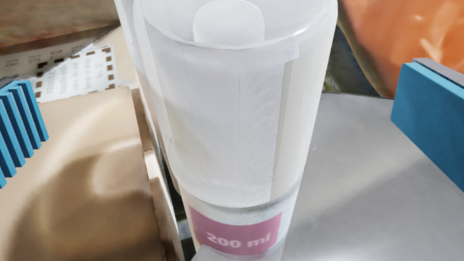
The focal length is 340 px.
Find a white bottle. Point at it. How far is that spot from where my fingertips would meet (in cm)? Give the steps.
Where the fingertips would meet: pixel (216, 100), depth ≈ 8.6 cm
White bottle: pixel (262, 219), depth ≈ 12.2 cm
Ahead = object depth - fingertip depth = 12.2 - 8.6 = 3.6 cm
Right of the fingertips ≈ 1.6 cm
Down from the fingertips ≈ 3.9 cm
Total distance = sqrt(ahead^2 + right^2 + down^2) = sqrt(3.6^2 + 1.6^2 + 3.9^2) = 5.5 cm
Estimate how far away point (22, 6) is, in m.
0.211
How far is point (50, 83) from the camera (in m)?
0.226
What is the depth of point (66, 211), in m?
0.134
